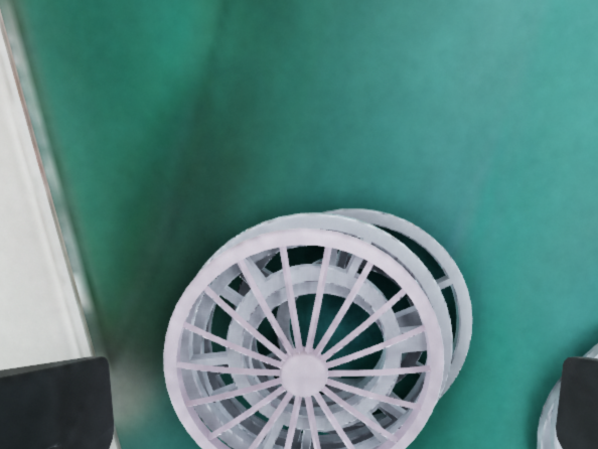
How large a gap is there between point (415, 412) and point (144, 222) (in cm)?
6.8

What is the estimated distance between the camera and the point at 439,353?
84mm

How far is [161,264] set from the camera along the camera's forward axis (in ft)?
0.338

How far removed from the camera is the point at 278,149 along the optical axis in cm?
9.8

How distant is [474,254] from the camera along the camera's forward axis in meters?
0.101

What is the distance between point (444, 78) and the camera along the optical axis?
0.095 meters

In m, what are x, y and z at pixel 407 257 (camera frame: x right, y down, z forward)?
(0.020, 0.006, 0.083)

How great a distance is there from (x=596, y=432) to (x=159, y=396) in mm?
88

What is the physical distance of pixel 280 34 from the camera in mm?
94

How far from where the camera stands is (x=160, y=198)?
0.100 meters

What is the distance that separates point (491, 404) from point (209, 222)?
0.078 metres

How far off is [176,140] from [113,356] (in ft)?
0.173

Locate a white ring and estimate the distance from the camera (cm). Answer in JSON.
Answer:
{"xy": [372, 217], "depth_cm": 9.6}

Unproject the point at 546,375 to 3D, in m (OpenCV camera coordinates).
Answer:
(0.058, 0.035, 0.106)

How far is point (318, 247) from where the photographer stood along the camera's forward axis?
10.2cm
